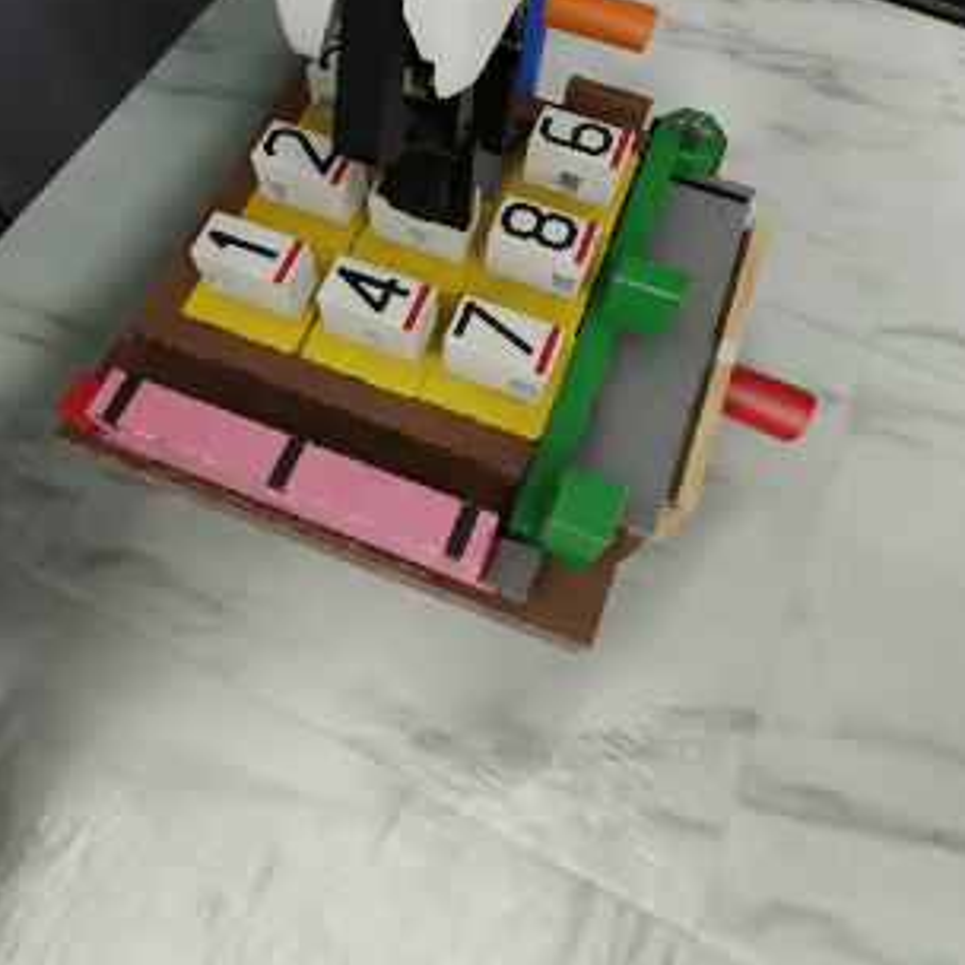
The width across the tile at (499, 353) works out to two inches.
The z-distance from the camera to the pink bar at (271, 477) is eight inches.
